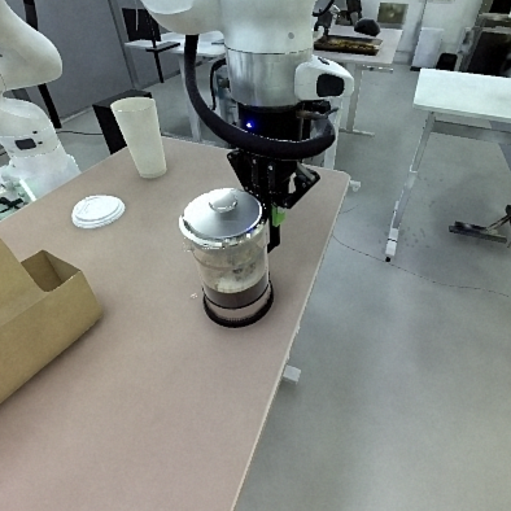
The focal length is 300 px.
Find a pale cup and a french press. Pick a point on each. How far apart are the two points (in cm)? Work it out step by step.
Pale cup: at (145, 158), depth ~ 66.4 cm
French press: at (241, 304), depth ~ 39.3 cm
Offset across the image ~ 34.7 cm
Depth offset = 66.4 - 39.3 = 27.1 cm
Straight-line distance = sqrt(offset across the image**2 + depth offset**2) = sqrt(34.7**2 + 27.1**2) = 44.0 cm
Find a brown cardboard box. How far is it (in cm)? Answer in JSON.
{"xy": [26, 301], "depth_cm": 32.8}
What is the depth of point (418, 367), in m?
1.27
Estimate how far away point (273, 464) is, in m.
1.01
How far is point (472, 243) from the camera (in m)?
1.87
